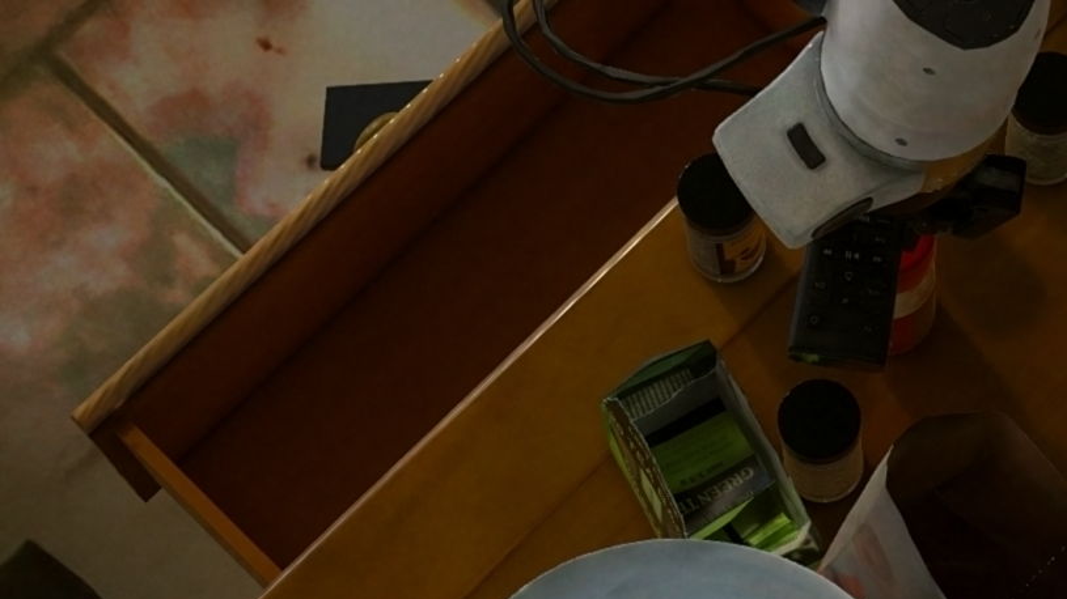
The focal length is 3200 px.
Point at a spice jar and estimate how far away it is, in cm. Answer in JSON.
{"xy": [742, 251], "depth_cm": 176.7}
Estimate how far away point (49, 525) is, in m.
2.703
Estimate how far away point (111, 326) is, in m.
2.752
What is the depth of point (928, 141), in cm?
136.9
